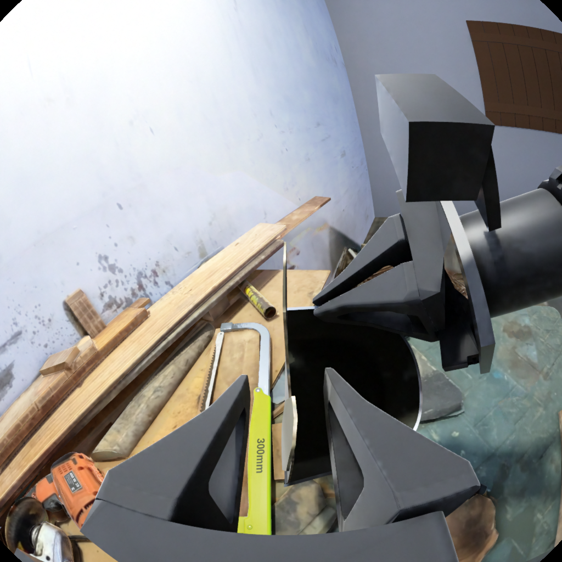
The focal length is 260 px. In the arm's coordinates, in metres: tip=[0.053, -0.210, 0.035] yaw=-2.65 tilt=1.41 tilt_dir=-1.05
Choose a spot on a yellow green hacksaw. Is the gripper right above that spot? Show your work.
Yellow green hacksaw: pixel (263, 507)
Spot straight below the gripper: (288, 386)
Error right in the image ~ -0.068 m
Error up in the image ~ -0.024 m
Image right, in the arm's axes = (cos(yaw), sin(yaw)) = (cos(-2.65), sin(-2.65)) = (-0.882, -0.472)
Image up, in the arm's axes = (-sin(yaw), cos(yaw)) = (0.472, -0.882)
Move = error right * image right + error up * image up = -0.068 * (-0.882, -0.472) + (-0.024) * (0.472, -0.882) = (0.049, 0.053) m
Goal = tip + move = (0.053, -0.210) + (0.049, 0.053) = (0.102, -0.157) m
Length of the move = sqrt(0.049**2 + 0.053**2) = 0.072 m
Lined up (within 0.02 m)? 0.072 >= 0.02, so no
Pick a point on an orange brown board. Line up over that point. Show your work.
Orange brown board: pixel (138, 313)
Spot straight below the gripper: (288, 386)
Error right in the image ~ -0.303 m
Error up in the image ~ 0.265 m
Image right, in the arm's axes = (cos(yaw), sin(yaw)) = (cos(-2.65), sin(-2.65)) = (-0.882, -0.472)
Image up, in the arm's axes = (-sin(yaw), cos(yaw)) = (0.472, -0.882)
Move = error right * image right + error up * image up = -0.303 * (-0.882, -0.472) + 0.265 * (0.472, -0.882) = (0.392, -0.091) m
Goal = tip + move = (0.053, -0.210) + (0.392, -0.091) = (0.445, -0.301) m
Length of the move = sqrt(0.392**2 + (-0.091)**2) = 0.402 m
Already lined up (within 0.02 m)? 0.402 >= 0.02, so no
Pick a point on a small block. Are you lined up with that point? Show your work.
Small block: pixel (61, 358)
Spot straight below the gripper: (288, 386)
Error right in the image ~ -0.395 m
Error up in the image ~ 0.126 m
Image right, in the arm's axes = (cos(yaw), sin(yaw)) = (cos(-2.65), sin(-2.65)) = (-0.882, -0.472)
Image up, in the arm's axes = (-sin(yaw), cos(yaw)) = (0.472, -0.882)
Move = error right * image right + error up * image up = -0.395 * (-0.882, -0.472) + 0.126 * (0.472, -0.882) = (0.408, 0.075) m
Goal = tip + move = (0.053, -0.210) + (0.408, 0.075) = (0.461, -0.135) m
Length of the move = sqrt(0.408**2 + 0.075**2) = 0.415 m
Lined up (within 0.02 m)? 0.415 >= 0.02, so no
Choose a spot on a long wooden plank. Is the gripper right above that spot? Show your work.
Long wooden plank: pixel (238, 278)
Spot straight below the gripper: (288, 386)
Error right in the image ~ -0.132 m
Error up in the image ~ 0.386 m
Image right, in the arm's axes = (cos(yaw), sin(yaw)) = (cos(-2.65), sin(-2.65)) = (-0.882, -0.472)
Image up, in the arm's axes = (-sin(yaw), cos(yaw)) = (0.472, -0.882)
Move = error right * image right + error up * image up = -0.132 * (-0.882, -0.472) + 0.386 * (0.472, -0.882) = (0.299, -0.278) m
Goal = tip + move = (0.053, -0.210) + (0.299, -0.278) = (0.352, -0.488) m
Length of the move = sqrt(0.299**2 + (-0.278)**2) = 0.408 m
Lined up (within 0.02 m)? 0.408 >= 0.02, so no
